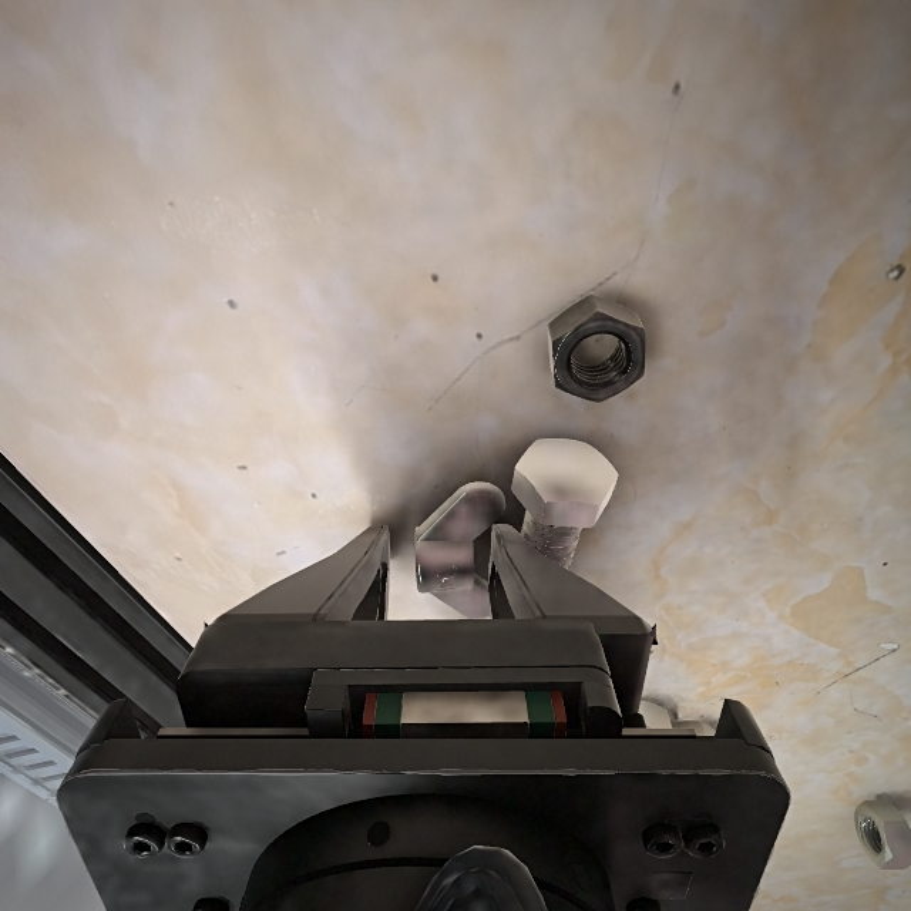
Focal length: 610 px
Input: Quick one: lateral offset from the jaws to the silver nut at (883, 829)? Tell me briefly.
Output: My estimate is 192 millimetres right.
Input: Quick one: lateral offset from the jaws to the point at (793, 745)? Tell me briefly.
Output: My estimate is 145 millimetres right.
Input: Quick one: lateral offset from the jaws to the point at (866, 785)? Tell me briefly.
Output: My estimate is 188 millimetres right.
